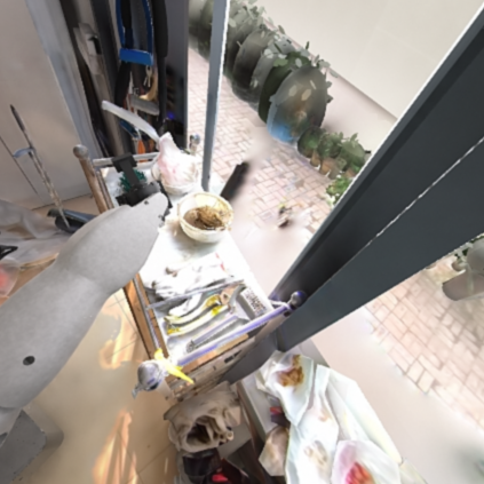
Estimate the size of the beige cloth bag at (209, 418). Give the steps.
Physical size ≈ 23.6 cm
Endpoints: (176, 432), (242, 406)
Size in pixels = √((242 - 176)² + (432 - 406)²) = 71 px
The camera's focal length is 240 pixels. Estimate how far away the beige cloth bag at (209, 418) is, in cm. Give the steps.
Distance = focal length · physical size / size in pixels = 240 · 23.6 / 71 = 79.8 cm
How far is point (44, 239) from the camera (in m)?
1.68
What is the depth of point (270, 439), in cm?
50.5
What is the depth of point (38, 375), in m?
0.28
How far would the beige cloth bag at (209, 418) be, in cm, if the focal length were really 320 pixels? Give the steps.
Distance = focal length · physical size / size in pixels = 320 · 23.6 / 71 = 106.4 cm
